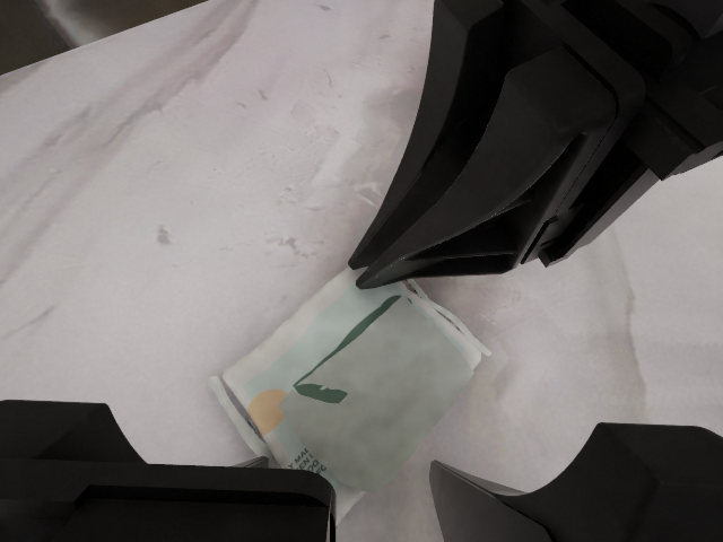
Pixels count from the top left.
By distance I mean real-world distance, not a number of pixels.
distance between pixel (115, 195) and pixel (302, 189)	0.144 meters
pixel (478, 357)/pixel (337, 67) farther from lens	pixel (337, 67)
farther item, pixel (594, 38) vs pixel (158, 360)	pixel (158, 360)
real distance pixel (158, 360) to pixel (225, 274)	0.065 meters
